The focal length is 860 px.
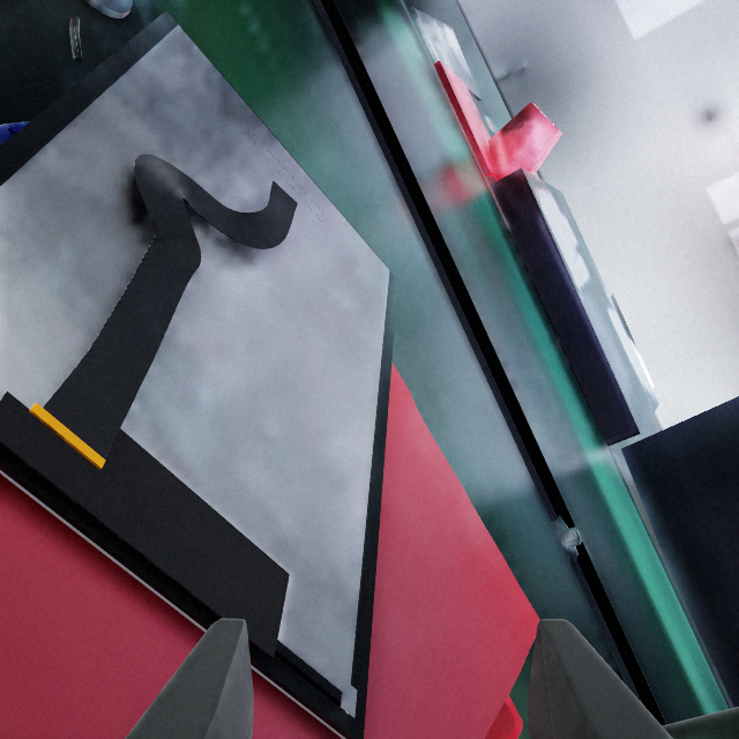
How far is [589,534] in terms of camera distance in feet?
2.57

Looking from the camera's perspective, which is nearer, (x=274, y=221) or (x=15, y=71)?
(x=274, y=221)

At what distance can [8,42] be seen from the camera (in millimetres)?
347

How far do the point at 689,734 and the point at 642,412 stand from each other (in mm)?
733

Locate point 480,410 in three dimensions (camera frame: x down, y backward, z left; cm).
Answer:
(3.2, -66.4, -8.6)

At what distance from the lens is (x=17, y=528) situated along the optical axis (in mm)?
157

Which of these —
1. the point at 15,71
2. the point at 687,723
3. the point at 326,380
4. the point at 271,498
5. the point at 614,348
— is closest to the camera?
the point at 271,498

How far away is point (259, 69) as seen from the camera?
22.20 inches

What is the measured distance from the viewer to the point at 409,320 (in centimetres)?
61.1

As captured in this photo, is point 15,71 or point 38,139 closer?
point 38,139

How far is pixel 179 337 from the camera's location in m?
0.22

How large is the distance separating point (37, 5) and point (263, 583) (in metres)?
0.30

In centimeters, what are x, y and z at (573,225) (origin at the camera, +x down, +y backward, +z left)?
(-20.5, -122.3, -29.1)

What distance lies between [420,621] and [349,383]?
3.13 inches

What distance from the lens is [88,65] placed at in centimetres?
39.0

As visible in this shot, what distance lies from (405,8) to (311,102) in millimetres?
506

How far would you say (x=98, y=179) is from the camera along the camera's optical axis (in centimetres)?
22.6
